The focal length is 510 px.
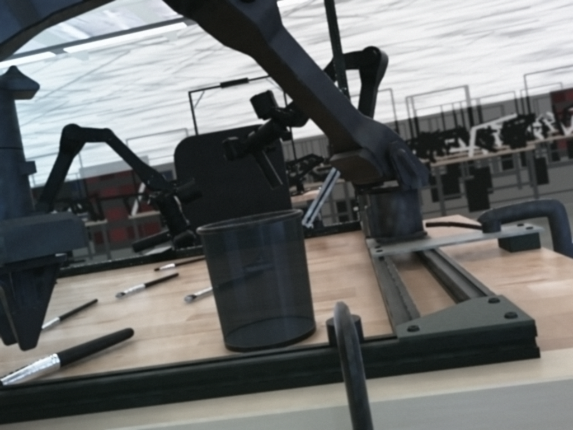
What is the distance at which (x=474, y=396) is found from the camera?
0.27m

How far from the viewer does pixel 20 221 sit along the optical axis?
33.6 cm

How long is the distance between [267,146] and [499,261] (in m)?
0.94

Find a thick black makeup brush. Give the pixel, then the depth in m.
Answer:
[59, 357], 0.431 m

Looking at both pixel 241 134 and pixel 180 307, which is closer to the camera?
pixel 180 307

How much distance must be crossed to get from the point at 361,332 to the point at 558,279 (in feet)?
0.76

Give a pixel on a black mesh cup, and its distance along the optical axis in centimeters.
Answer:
(242, 252), 37.8 centimeters

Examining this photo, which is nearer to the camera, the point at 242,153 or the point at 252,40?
the point at 252,40

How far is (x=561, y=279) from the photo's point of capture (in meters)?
0.44

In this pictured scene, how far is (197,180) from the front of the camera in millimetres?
2127

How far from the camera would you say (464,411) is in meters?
0.27

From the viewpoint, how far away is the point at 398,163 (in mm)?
618

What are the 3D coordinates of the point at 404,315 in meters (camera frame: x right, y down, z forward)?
(0.084, 0.071, 0.364)

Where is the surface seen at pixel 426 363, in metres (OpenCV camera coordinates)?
(0.081, 0.086, 0.298)

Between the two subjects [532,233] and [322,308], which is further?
[532,233]

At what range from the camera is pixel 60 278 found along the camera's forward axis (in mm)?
1124

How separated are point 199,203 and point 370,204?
153.4cm

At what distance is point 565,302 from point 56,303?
69.7 cm

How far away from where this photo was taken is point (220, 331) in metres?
0.47
